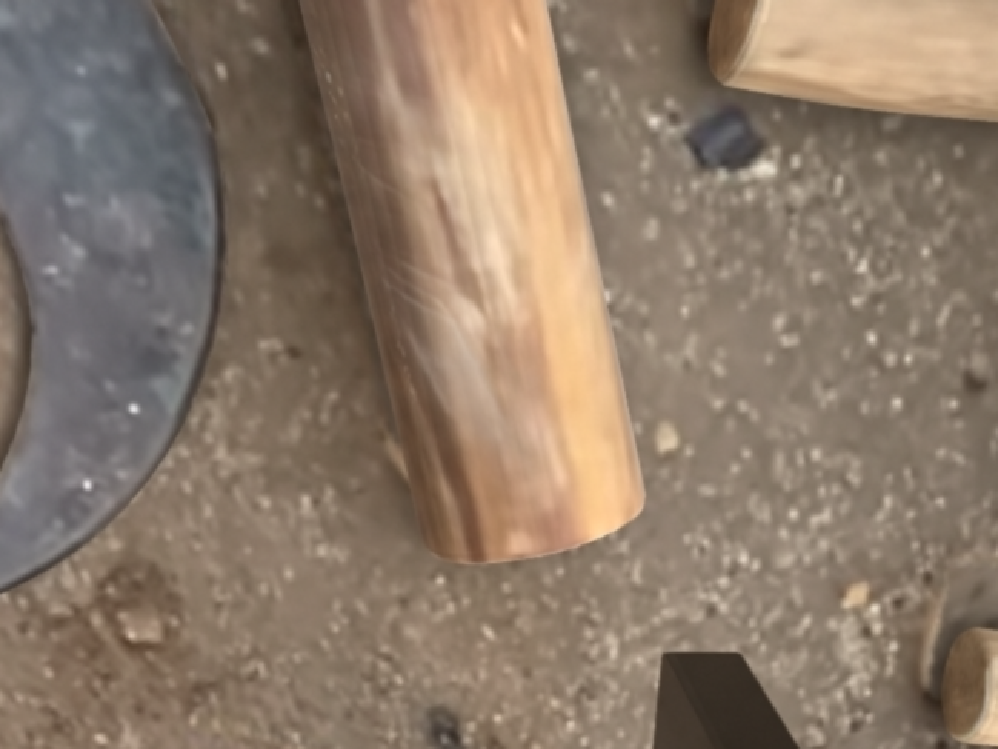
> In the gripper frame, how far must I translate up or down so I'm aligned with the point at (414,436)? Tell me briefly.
Move the gripper 1.9 inches down.
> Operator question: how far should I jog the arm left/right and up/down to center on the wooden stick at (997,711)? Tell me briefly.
It needs 8.8 inches to the right and 5.6 inches down.
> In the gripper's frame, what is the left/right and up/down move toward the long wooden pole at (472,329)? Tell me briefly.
Shift 2.0 inches to the right and 0.6 inches down.
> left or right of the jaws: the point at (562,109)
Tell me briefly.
For the point at (562,109), it's right.
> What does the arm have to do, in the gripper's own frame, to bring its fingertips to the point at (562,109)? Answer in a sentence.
Go 3.0 inches to the right, 1.5 inches up and 11.0 inches forward.
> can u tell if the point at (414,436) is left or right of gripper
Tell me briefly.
The point at (414,436)? right.
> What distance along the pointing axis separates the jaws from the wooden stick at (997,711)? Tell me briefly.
Roughly 11.1 inches.
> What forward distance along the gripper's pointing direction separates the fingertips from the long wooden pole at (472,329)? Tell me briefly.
Approximately 9.9 inches.
